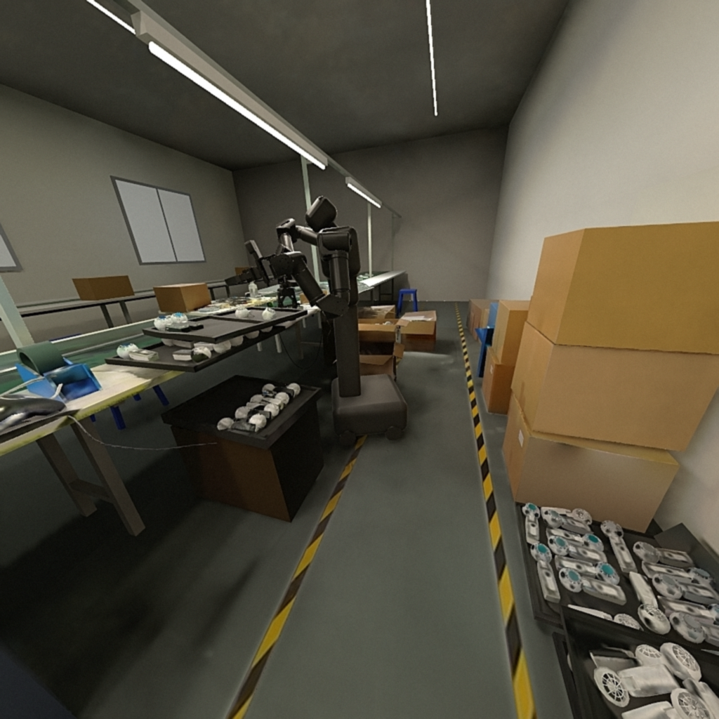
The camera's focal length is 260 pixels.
Prompt: depth from camera for the low black tray near (231, 392)
(1) 133.6 cm
(2) 224.1 cm
(3) 79.6 cm
Response: (1)

Prompt: Which sits in front relative to the camera, the cardboard carton near (260, 477) or point (409, 493)?
(1) point (409, 493)
(2) the cardboard carton near (260, 477)
Response: (2)

Prompt: What's the depth to the cardboard box near (582, 383)?
(1) 94.2 cm
(2) 61.8 cm
(3) 143.6 cm
Response: (1)

Prompt: Could you tell me how far apart the cardboard box near (582, 383) and point (289, 677) really are?
(1) 130.3 cm
(2) 222.0 cm
Response: (1)

Prompt: What's the distance from my viewpoint to point (260, 442)?
(1) 96.4 cm
(2) 54.5 cm
Response: (1)

